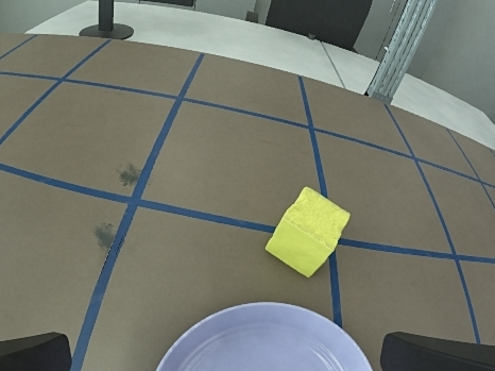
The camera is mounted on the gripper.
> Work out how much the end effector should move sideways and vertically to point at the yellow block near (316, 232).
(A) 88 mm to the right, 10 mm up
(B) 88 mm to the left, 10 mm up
A
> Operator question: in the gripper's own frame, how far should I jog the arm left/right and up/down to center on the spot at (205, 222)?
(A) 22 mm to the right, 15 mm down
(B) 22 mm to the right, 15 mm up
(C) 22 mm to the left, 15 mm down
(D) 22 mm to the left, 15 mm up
D
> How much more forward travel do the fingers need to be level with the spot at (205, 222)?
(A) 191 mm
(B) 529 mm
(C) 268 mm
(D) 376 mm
C
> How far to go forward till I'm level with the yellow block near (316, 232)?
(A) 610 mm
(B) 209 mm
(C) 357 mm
B
